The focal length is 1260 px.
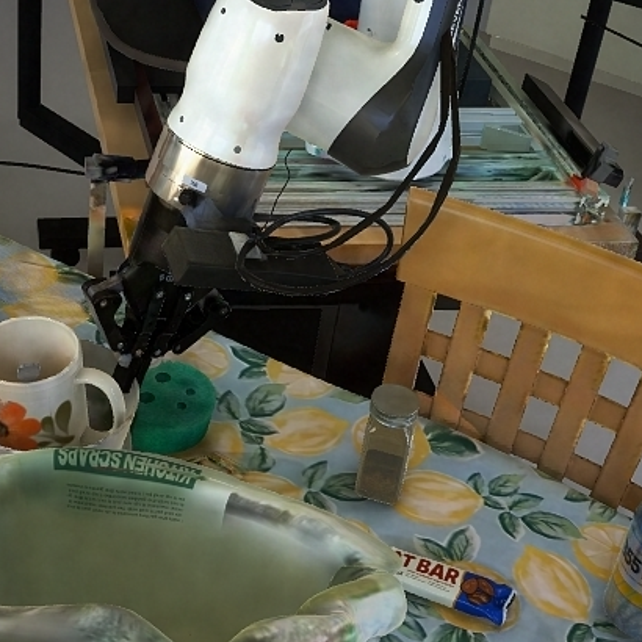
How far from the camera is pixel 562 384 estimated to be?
121.0 cm

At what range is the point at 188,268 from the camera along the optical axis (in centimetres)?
85.9

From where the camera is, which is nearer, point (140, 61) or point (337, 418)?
point (337, 418)

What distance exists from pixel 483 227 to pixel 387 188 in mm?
268

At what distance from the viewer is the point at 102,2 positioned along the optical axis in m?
1.733

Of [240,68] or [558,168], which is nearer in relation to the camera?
[240,68]

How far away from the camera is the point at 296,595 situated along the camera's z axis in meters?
0.840

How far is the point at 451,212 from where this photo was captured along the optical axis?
118.9 cm

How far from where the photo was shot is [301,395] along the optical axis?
1253mm

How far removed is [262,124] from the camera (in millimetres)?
895

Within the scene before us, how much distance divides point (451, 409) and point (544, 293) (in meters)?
0.153

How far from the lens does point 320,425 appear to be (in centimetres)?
122.1

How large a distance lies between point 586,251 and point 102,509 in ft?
1.777

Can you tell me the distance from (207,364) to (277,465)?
15.9 cm

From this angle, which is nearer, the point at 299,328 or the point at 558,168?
the point at 558,168

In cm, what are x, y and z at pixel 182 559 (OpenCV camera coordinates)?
(-9.5, 16.3, 86.3)

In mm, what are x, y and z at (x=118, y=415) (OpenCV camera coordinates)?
(-158, 74, 981)

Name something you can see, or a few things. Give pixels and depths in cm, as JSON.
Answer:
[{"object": "snack bar", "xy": [458, 587], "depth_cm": 105.4}, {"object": "wooden chair", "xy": [589, 296], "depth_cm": 117.5}, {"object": "spice jar", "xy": [384, 472], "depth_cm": 112.1}]
